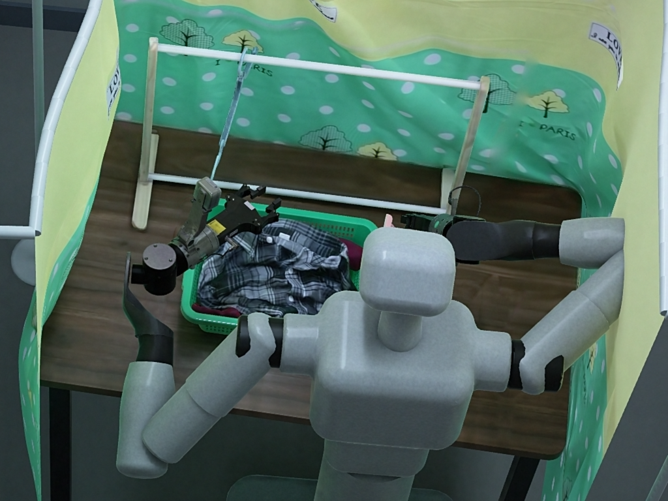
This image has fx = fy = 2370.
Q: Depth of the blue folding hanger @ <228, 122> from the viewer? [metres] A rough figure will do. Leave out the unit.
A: 4.3
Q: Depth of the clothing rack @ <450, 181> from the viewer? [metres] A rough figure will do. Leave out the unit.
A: 4.7
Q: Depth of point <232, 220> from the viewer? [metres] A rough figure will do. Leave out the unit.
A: 4.2
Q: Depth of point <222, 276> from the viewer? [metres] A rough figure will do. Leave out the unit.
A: 4.4
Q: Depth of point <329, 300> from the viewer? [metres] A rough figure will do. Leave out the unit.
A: 3.9
